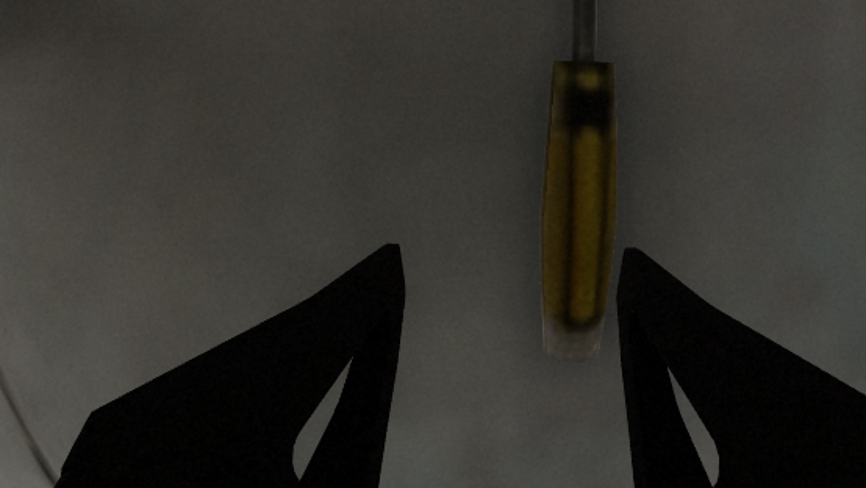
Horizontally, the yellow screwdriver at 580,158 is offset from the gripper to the right.
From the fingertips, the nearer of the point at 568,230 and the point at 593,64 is the point at 568,230.
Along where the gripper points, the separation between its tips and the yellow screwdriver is 1.2 inches.
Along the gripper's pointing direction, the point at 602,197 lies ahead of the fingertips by 1.1 inches.
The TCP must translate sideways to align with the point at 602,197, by 0.9 inches right.
